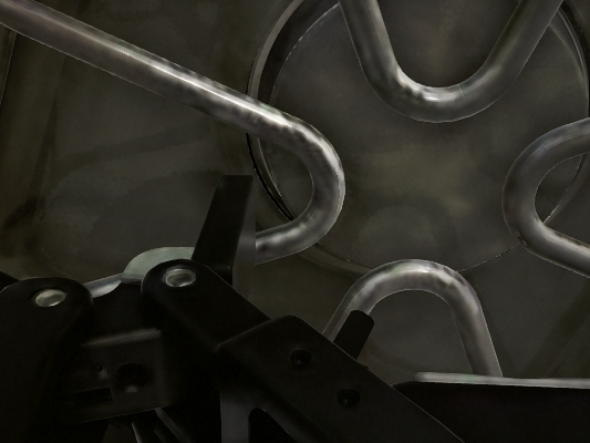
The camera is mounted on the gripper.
Depth of the grate seen at x=169, y=76 from the viewer (centimeters)?
Approximately 14.6 centimeters.
Which one is less deep in the scene, point x=223, y=59 or point x=436, y=89?
That would be point x=436, y=89.
Is point x=423, y=11 in excess of 10 centimeters from the lens?
Yes.
Which is nearer to us in this shot, point x=374, y=79 or point x=205, y=205?
The nearer one is point x=374, y=79.
Estimate the distance from the camera to point x=82, y=366. Report lengths in centimeters.
10.7 centimeters or so.
How far away from the viewer does point x=452, y=412 sit (centimeters)?
It's about 9.0 centimeters away.
